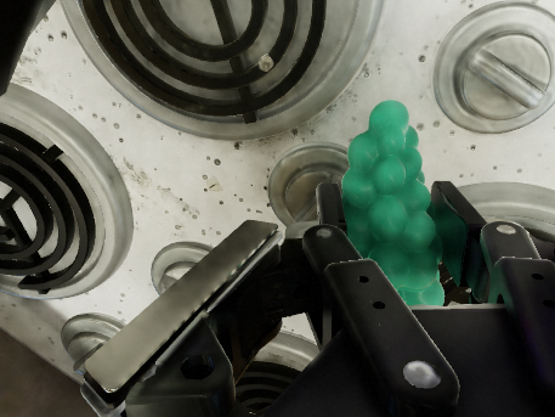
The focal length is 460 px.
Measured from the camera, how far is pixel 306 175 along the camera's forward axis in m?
0.214

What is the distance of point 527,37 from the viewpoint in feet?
0.558

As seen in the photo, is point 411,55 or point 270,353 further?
point 270,353

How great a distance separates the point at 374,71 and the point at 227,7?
6.6cm

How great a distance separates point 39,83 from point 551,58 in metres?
0.226

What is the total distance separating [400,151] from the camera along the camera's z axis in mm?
143

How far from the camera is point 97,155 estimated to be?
0.762 feet

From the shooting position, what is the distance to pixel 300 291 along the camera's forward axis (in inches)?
4.86

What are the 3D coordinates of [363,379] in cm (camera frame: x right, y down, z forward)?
(1.5, 3.0, 8.0)

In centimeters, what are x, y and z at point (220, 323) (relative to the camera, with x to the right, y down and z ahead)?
(-1.2, 2.5, 9.9)

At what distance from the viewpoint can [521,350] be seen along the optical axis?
0.082 meters

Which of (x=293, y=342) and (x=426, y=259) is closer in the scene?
(x=426, y=259)

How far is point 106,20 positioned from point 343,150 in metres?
0.114

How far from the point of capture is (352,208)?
0.493 ft

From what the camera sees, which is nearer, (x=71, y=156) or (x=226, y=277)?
(x=226, y=277)

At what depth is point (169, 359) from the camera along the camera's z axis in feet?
0.271

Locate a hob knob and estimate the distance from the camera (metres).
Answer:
(511, 77), 0.169 metres

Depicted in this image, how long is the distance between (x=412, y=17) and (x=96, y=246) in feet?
0.661
